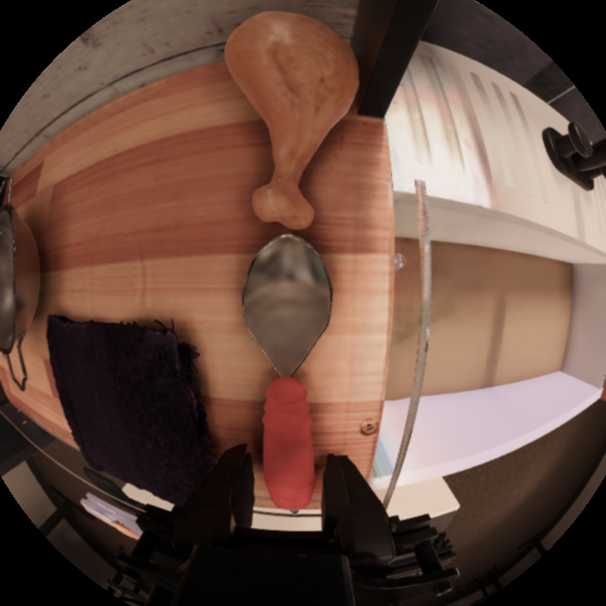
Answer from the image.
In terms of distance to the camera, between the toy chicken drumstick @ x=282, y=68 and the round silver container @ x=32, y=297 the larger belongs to the round silver container.
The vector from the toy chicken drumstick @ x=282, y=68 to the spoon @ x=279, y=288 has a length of 7 centimetres.
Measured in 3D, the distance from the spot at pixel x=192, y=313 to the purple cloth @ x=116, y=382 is 5 centimetres.
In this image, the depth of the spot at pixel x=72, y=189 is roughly 8 centimetres.
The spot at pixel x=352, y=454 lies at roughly 10 centimetres from the camera.
